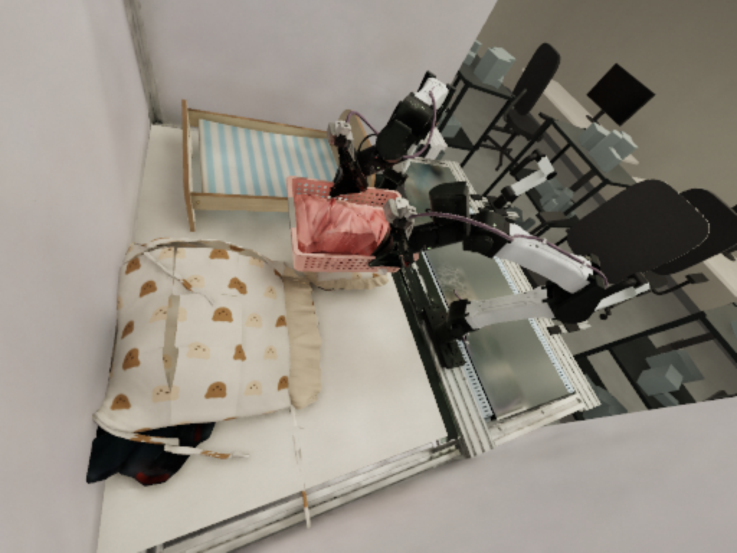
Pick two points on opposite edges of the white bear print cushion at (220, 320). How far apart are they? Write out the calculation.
Real size: about 46.3 cm
Endpoints: (196, 455), (235, 245)
Size in pixels = sqrt((235 - 196)^2 + (455 - 245)^2) = 214 px
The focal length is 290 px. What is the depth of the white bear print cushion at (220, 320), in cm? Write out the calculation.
Depth = focal length * real size / size in pixels = 290 * 46.3 / 214 = 62.7 cm
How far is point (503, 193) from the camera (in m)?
1.411
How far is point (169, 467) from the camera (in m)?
0.528
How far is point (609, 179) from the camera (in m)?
1.744
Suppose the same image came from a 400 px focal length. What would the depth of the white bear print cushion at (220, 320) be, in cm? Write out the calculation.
Depth = focal length * real size / size in pixels = 400 * 46.3 / 214 = 86.5 cm
